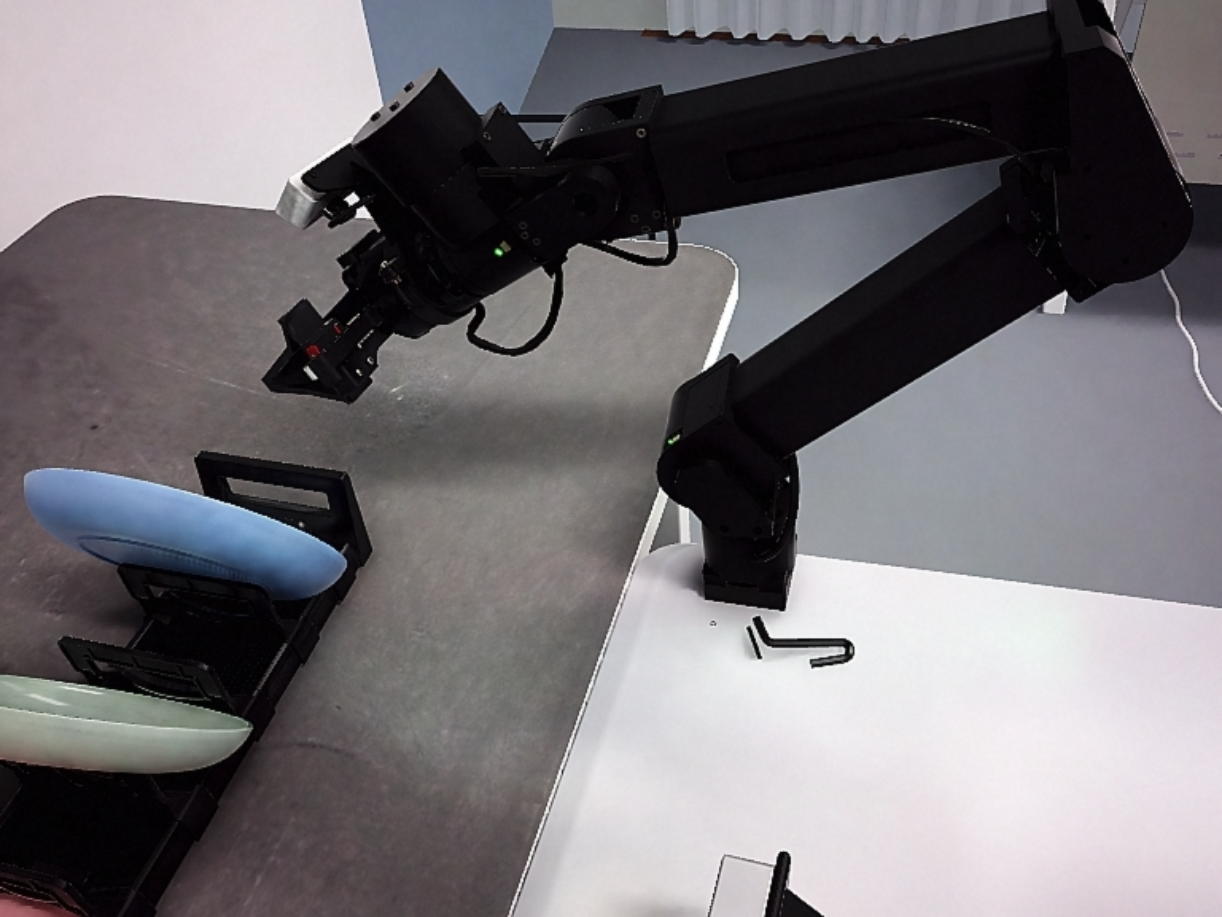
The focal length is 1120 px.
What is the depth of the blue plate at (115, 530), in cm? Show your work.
Actual size ~ 18.4 cm
Edges: (25, 500), (345, 569)
Size in pixels = sqrt((345 - 25)**2 + (569 - 500)**2) = 327 px
Distance = focal length * actual size / size in pixels = 1120 * 18.4 / 327 = 63.0 cm
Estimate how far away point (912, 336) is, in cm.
58.7
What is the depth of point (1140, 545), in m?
1.78
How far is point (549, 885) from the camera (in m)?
0.61
